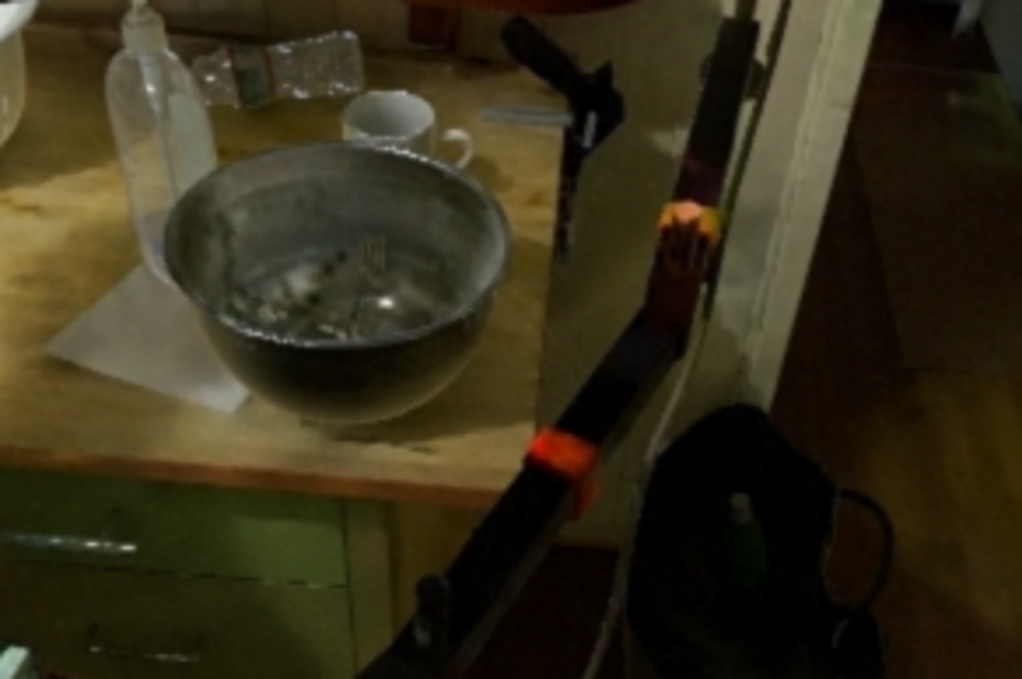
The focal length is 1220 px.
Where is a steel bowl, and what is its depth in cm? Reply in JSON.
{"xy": [411, 355], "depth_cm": 86.7}
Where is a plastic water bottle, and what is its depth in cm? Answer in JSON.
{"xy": [306, 57], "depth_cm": 125.9}
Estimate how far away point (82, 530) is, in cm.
103.9
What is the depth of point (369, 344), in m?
0.833
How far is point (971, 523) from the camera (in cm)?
220.5
